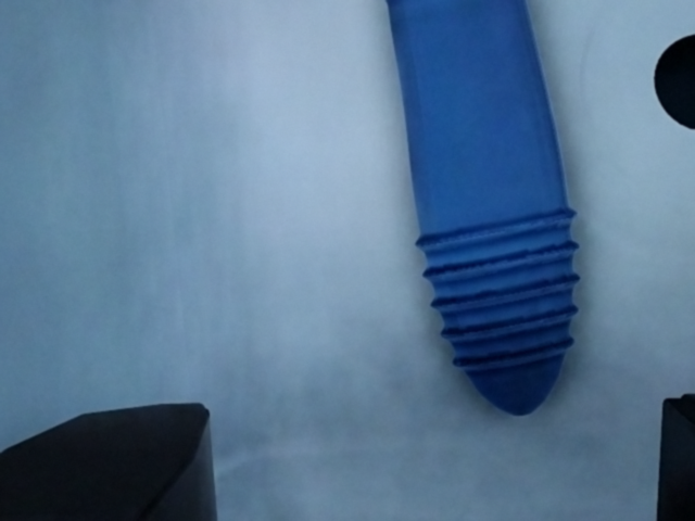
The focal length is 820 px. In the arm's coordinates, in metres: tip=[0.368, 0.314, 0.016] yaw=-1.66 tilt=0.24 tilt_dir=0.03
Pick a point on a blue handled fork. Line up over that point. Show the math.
Blue handled fork: at (456, 85)
Where the gripper would land: (406, 364)
Gap right in the picture: about 0.006 m
Gap up in the picture: about 0.044 m
Picture right, in the arm's axes = (cos(yaw), sin(yaw)) = (cos(-1.66), sin(-1.66)) = (-0.089, -0.996)
Picture up, in the arm's axes = (-sin(yaw), cos(yaw)) = (0.996, -0.089)
Move = gap right * picture right + gap up * picture up = 0.006 * (-0.089, -0.996) + 0.044 * (0.996, -0.089) = (0.043, -0.010) m
New position = tip + move = (0.368, 0.314) + (0.043, -0.010) = (0.411, 0.304) m
Distance to move = sqrt(0.043^2 + (-0.010)^2) = 0.044 m
Already lined up (within 0.02 m)? 0.044 >= 0.02, so no
